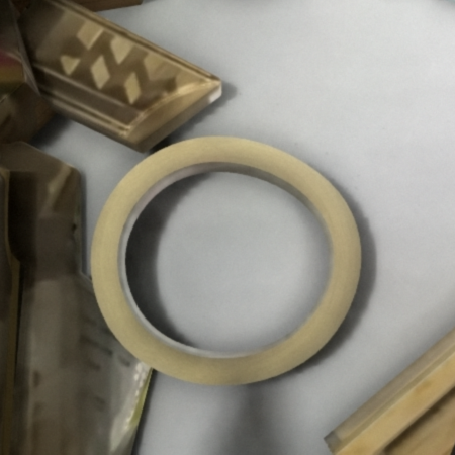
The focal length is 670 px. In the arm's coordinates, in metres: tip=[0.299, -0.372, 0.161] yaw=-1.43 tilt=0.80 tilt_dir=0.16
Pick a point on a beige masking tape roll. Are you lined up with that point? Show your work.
Beige masking tape roll: at (207, 153)
Spot straight below the gripper: (207, 306)
Offset right in the image ≈ 0.000 m
Offset up in the image ≈ 0.059 m
Image right, in the arm's axes = (cos(yaw), sin(yaw)) = (cos(-1.43), sin(-1.43)) = (0.140, -0.990)
Image up, in the arm's axes = (-sin(yaw), cos(yaw)) = (0.990, 0.140)
Move = offset right * image right + offset up * image up = 0.000 * (0.140, -0.990) + 0.059 * (0.990, 0.140) = (0.058, 0.008) m
Target = tip + move = (0.299, -0.372) + (0.058, 0.008) = (0.357, -0.364) m
Length of the move = sqrt(0.058^2 + 0.008^2) = 0.059 m
Lined up (within 0.02 m)? 0.059 >= 0.02, so no
